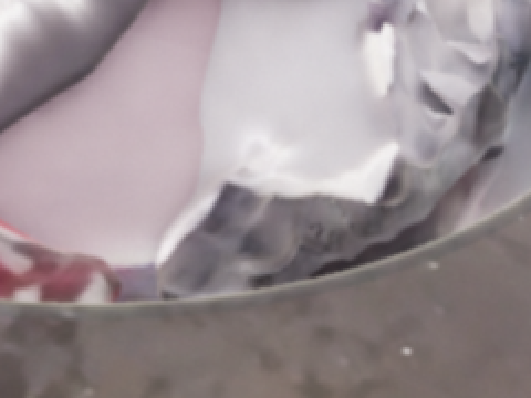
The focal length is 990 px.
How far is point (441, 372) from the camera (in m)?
0.257
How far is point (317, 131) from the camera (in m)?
0.436
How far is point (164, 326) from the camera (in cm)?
26.2
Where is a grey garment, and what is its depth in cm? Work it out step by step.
Location: (306, 98)
Edges: (208, 66), (499, 140)
Span in the image = sqrt((499 - 208)**2 + (140 - 66)**2) = 300 px
Physical span ~ 14.5 cm
Depth = focal length * physical span / span in the image = 990 * 14.5 / 300 = 47.9 cm
